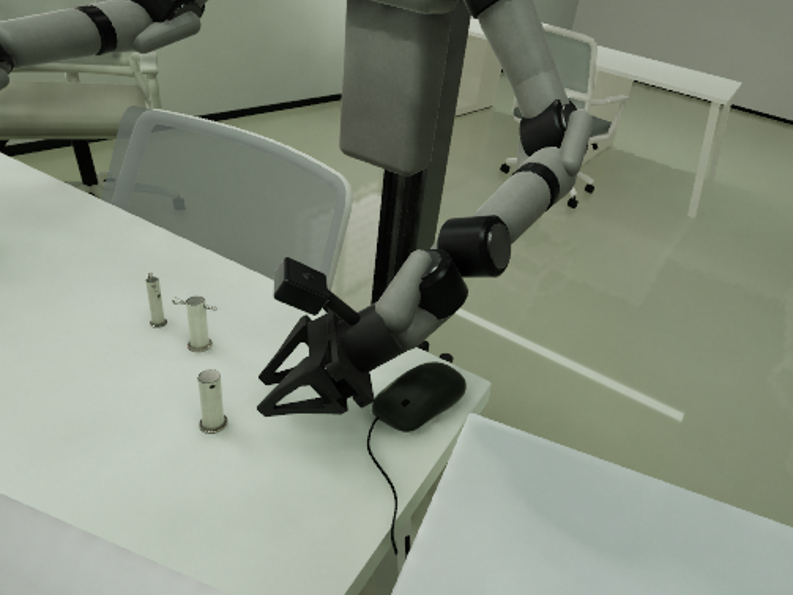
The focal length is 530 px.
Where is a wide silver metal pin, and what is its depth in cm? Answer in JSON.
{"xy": [213, 403], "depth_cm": 50.9}
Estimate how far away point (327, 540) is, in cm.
45.6
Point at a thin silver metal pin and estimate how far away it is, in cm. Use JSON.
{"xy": [158, 322], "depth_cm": 63.5}
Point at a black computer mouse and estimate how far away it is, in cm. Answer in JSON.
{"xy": [439, 390], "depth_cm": 58.5}
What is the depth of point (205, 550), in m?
0.431
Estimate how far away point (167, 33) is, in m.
0.819
